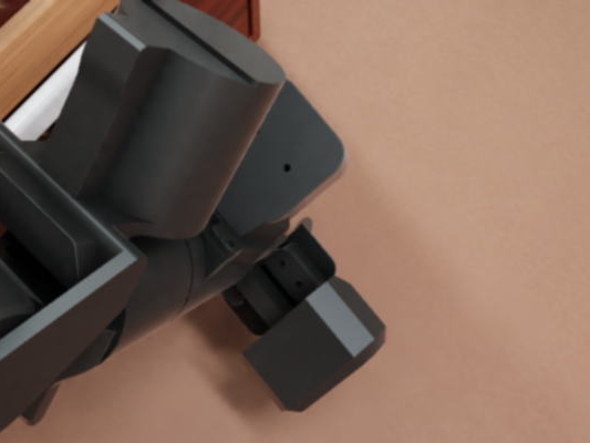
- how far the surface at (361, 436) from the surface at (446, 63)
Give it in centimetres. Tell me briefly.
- roughly 27.2 cm
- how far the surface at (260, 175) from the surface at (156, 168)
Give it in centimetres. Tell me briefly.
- roughly 8.7 cm
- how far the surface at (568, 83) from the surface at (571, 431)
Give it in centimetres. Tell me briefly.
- roughly 24.7 cm
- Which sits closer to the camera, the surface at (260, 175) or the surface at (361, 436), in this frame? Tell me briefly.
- Looks like the surface at (260, 175).
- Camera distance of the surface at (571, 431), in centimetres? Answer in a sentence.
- The depth is 43.1 cm.
